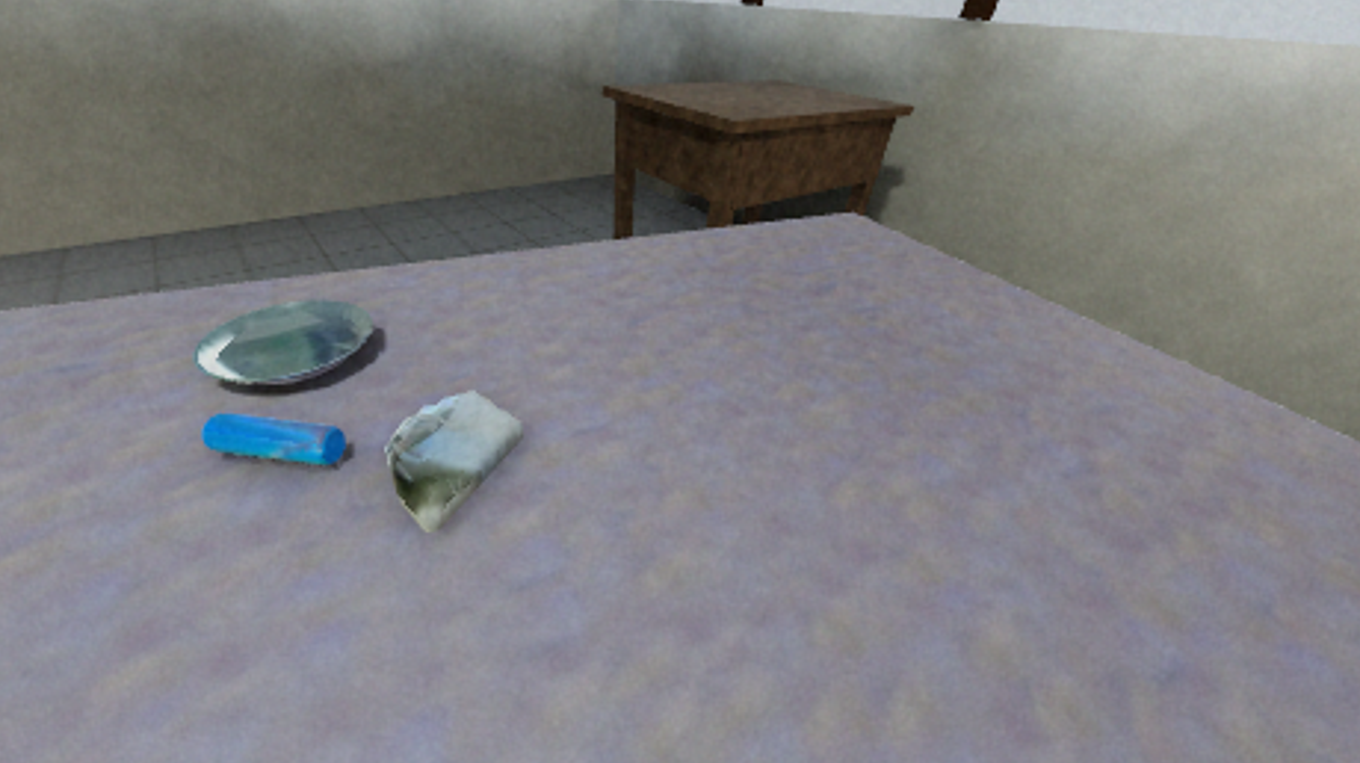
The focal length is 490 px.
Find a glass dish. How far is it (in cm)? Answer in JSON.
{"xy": [276, 332], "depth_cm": 29.9}
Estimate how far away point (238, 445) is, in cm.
21.4
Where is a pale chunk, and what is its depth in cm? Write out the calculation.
Location: (430, 448)
Edges: (399, 497), (493, 403)
Size in the image = sqrt((493 - 399)**2 + (497 - 403)**2) = 133 px
True size ~ 6.3 cm
Distance from the camera = focal length * true size / size in the image = 490 * 6.3 / 133 = 23.2 cm
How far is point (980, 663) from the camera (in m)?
0.171
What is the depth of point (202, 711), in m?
0.146
